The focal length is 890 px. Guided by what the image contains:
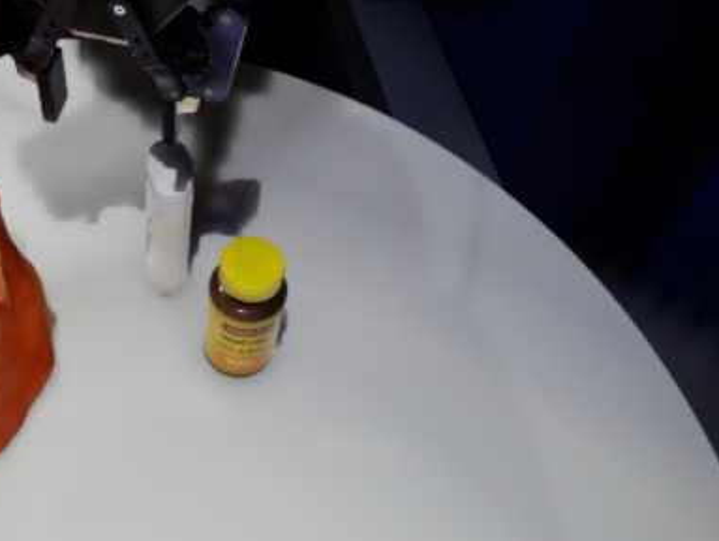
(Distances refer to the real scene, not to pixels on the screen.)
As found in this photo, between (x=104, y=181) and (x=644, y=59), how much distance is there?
111.3 centimetres

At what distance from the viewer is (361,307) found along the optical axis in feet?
2.189

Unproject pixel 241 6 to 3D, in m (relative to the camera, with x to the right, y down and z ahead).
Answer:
(-0.053, -0.118, 0.390)

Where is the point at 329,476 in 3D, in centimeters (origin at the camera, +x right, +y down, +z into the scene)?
(-2.0, 13.3, 58.9)

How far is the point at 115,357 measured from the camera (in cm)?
60.4

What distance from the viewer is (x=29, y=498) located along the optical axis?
54.1cm

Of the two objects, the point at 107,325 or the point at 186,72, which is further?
the point at 107,325

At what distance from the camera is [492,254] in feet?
2.361

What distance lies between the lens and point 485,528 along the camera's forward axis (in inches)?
23.29

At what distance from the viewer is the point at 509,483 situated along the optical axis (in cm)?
61.3

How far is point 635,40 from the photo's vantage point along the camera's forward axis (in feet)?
4.846

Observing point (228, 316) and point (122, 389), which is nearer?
point (228, 316)

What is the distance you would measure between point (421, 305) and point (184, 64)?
305 mm

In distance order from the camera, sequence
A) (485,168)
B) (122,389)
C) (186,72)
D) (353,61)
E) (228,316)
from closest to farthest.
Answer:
(186,72), (228,316), (122,389), (485,168), (353,61)

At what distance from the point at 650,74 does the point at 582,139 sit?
170mm

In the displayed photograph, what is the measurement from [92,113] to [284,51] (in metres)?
0.331

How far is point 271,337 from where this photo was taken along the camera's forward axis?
583 millimetres

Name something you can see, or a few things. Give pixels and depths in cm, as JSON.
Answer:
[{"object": "white shampoo bottle", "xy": [169, 245], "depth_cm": 58.8}, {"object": "brown bottle", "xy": [237, 350], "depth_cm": 58.0}]
